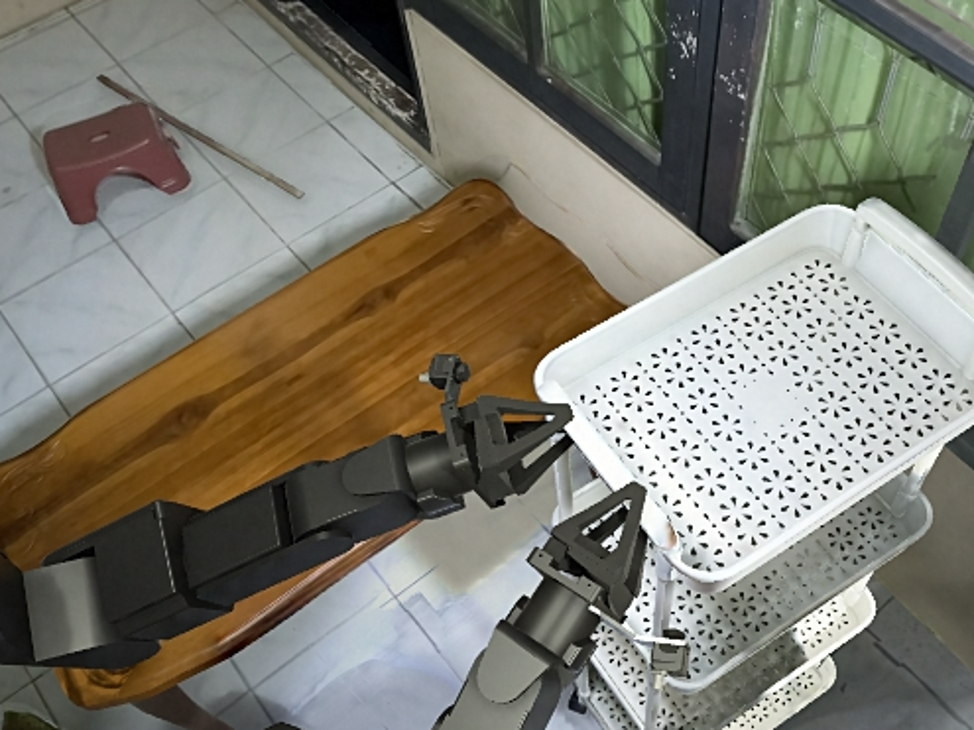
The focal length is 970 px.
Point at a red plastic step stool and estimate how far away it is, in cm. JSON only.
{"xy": [144, 146], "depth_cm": 225.6}
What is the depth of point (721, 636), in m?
1.099
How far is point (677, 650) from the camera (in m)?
0.715
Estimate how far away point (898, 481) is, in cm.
113.8
